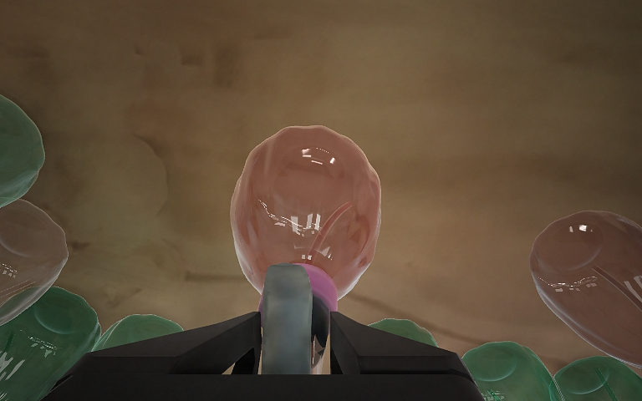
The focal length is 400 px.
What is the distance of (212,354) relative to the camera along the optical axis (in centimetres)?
8.7

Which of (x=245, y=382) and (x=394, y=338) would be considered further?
(x=394, y=338)

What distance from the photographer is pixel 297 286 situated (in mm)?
120

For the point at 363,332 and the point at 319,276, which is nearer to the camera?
the point at 363,332

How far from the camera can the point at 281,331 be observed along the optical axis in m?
0.117

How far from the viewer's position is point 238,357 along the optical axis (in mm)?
109

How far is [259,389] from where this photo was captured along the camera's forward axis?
0.062 metres

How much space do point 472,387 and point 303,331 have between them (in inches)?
2.45

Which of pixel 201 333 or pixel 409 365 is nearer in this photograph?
pixel 409 365

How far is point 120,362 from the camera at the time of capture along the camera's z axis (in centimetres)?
6.8

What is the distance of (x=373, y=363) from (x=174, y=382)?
0.032m

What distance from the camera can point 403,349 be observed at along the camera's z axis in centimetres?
7.5

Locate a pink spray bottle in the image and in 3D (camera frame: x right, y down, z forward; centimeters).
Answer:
(288,200), at (-1.4, 0.0, 17.8)

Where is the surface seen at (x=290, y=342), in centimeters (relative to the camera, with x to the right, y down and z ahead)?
(-0.9, 4.1, 11.7)

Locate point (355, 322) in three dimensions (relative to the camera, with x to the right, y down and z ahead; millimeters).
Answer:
(10, 34, 111)

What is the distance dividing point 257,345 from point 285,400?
7.8 cm

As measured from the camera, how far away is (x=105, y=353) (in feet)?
0.235
